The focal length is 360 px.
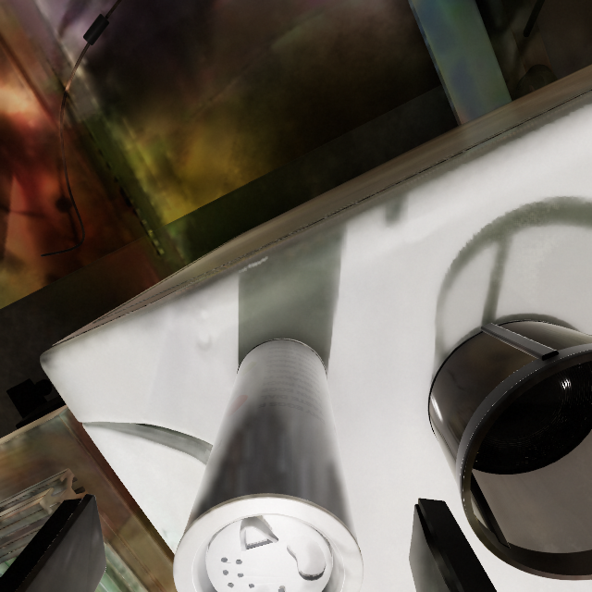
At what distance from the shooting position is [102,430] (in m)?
0.238

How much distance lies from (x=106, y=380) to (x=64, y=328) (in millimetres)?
1090

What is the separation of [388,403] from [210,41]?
1068 millimetres

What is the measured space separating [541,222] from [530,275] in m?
0.022

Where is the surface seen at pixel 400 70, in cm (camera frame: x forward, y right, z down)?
(94.2, 27.3, -59.1)

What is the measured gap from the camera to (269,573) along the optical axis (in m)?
0.079

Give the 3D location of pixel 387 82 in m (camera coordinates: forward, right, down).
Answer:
(0.948, 0.241, -0.564)

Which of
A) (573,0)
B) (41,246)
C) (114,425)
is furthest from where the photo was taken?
(41,246)

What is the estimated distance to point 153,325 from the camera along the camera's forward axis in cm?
16.6

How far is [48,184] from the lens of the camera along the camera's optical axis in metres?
1.008

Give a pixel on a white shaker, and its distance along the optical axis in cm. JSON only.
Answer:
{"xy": [243, 518], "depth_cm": 7.6}

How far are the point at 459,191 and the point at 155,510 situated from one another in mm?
277

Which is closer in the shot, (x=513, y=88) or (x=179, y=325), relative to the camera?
(x=179, y=325)

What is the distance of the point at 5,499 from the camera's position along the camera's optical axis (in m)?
0.340

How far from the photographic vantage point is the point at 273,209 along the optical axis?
1.028 m

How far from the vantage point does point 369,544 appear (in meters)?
0.184

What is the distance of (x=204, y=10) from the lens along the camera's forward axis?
907 millimetres

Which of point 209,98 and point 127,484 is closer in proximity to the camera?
point 127,484
